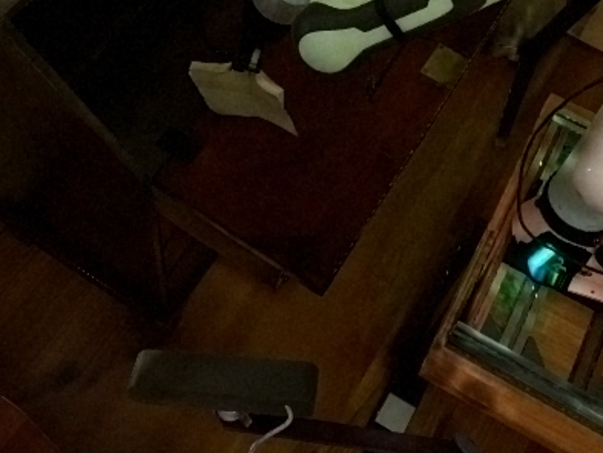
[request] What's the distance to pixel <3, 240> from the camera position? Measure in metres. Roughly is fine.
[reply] 2.2
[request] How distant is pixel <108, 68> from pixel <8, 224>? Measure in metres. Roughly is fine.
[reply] 0.7
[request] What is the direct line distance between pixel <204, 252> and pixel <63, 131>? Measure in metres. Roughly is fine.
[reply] 0.7
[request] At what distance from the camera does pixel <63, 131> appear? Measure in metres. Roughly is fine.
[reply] 1.3
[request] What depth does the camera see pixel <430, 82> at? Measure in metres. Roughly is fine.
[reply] 1.5
